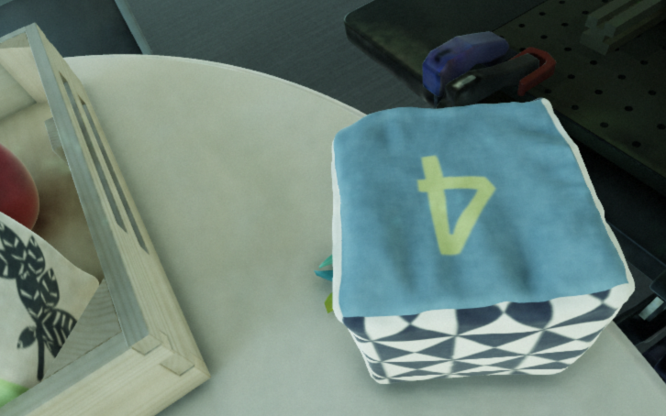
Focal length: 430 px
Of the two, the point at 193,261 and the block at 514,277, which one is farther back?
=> point at 193,261
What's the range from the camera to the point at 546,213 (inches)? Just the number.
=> 4.9
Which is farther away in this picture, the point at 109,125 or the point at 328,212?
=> point at 109,125
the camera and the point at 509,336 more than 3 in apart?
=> yes
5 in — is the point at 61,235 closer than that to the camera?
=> no
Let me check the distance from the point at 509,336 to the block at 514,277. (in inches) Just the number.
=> 0.8
